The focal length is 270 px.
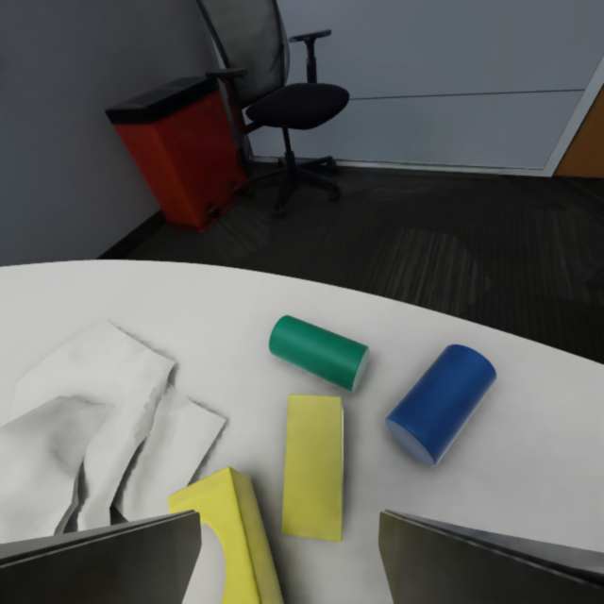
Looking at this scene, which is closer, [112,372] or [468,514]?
[468,514]

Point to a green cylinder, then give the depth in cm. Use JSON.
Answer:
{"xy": [289, 337], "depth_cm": 17.3}

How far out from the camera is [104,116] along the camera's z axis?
4.345 ft

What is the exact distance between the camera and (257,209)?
5.603 feet

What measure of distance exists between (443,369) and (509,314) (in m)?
1.069

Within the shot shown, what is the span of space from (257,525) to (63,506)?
0.306 feet

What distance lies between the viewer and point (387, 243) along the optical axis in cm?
131.9

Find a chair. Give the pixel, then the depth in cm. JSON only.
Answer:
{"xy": [243, 32], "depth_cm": 133.2}

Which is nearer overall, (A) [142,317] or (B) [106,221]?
(A) [142,317]

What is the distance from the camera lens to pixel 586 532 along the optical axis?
0.118m

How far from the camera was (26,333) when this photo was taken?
0.249 meters

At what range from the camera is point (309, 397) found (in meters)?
0.147

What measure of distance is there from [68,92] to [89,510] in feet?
5.685

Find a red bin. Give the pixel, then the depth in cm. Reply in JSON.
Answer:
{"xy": [195, 173], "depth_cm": 146.9}

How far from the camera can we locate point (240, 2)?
129.0 cm

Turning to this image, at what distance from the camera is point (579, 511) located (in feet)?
0.402

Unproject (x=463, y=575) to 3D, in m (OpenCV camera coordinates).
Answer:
(0.023, 0.038, 0.038)

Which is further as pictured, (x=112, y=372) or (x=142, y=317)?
(x=142, y=317)

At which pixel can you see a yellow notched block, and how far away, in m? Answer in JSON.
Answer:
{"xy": [231, 511], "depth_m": 0.115}

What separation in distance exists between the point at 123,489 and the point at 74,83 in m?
1.752

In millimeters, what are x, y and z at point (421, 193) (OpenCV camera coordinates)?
(692, -626, 1562)

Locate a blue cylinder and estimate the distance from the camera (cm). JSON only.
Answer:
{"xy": [455, 402], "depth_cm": 13.4}
